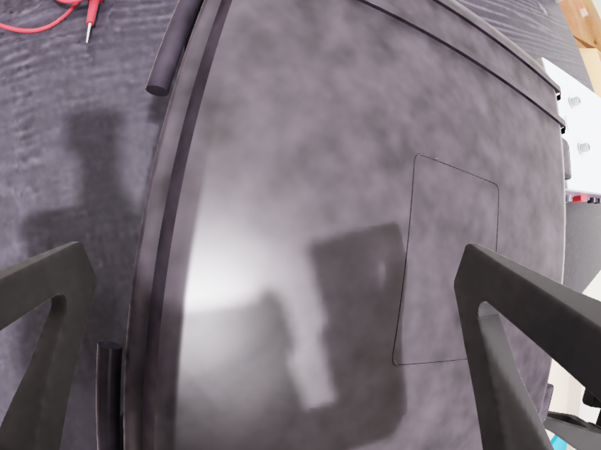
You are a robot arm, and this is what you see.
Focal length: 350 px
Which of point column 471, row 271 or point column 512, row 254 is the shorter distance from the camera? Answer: point column 471, row 271
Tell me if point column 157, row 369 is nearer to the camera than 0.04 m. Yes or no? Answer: No
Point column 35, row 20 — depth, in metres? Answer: 0.164
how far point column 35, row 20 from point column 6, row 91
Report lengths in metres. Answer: 0.056
